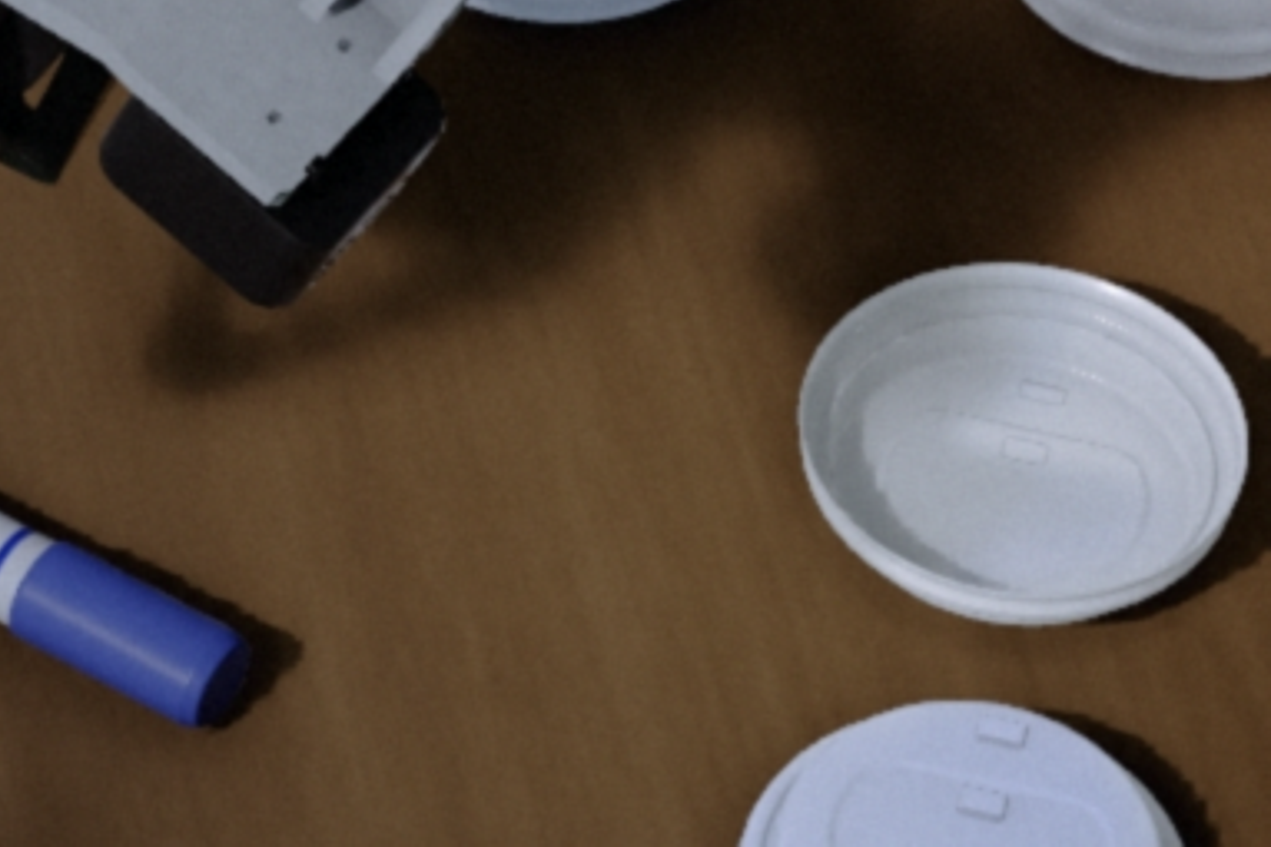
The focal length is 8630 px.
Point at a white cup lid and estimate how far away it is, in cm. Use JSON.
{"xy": [1103, 440], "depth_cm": 159.0}
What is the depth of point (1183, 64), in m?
1.655
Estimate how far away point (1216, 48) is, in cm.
165.1
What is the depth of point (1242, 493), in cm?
158.3
